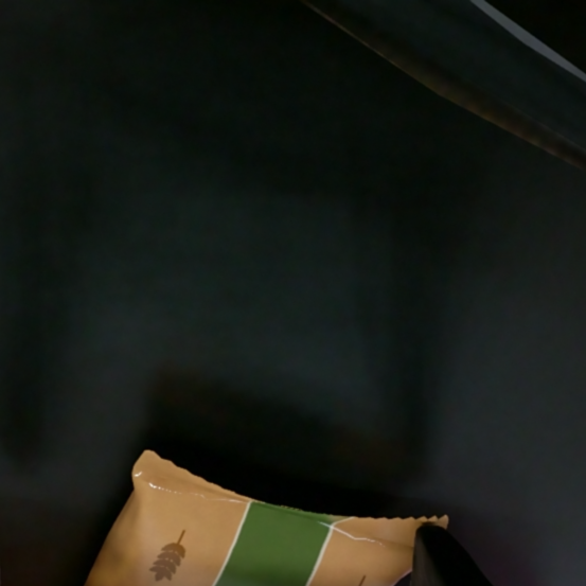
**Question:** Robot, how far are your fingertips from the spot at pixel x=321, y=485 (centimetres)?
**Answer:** 2.9

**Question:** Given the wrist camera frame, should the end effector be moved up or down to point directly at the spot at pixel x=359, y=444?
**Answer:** up

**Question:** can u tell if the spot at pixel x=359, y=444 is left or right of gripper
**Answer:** right

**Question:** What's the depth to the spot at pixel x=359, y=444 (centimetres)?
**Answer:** 14.5

